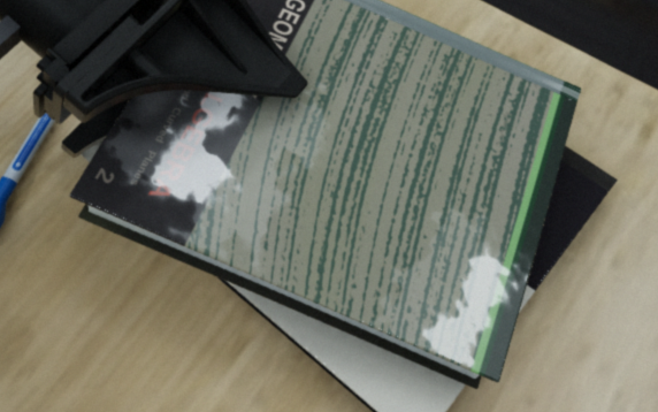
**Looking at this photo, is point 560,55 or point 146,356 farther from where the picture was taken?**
Point 560,55 lies farther out.

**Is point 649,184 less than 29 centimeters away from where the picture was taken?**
No

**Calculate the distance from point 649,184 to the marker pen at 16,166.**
The distance is about 44 centimeters.

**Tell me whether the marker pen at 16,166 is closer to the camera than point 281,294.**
No

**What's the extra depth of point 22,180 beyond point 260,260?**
11 centimeters, approximately.

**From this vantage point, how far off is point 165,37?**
Close to 31 centimeters.

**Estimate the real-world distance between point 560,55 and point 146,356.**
It comes to 37 centimeters.

